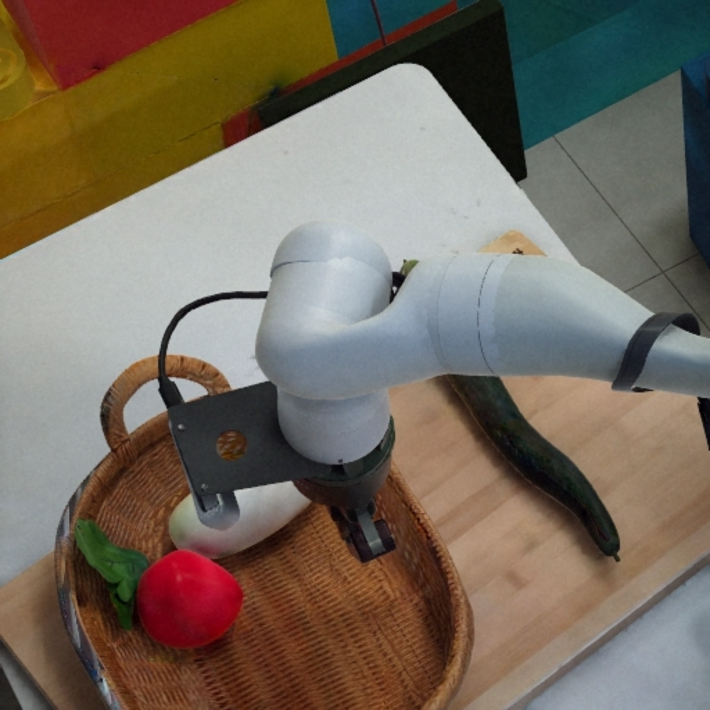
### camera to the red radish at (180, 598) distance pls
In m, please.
1.79 m

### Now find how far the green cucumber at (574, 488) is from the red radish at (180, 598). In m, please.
0.32 m

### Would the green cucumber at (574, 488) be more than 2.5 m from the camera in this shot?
No

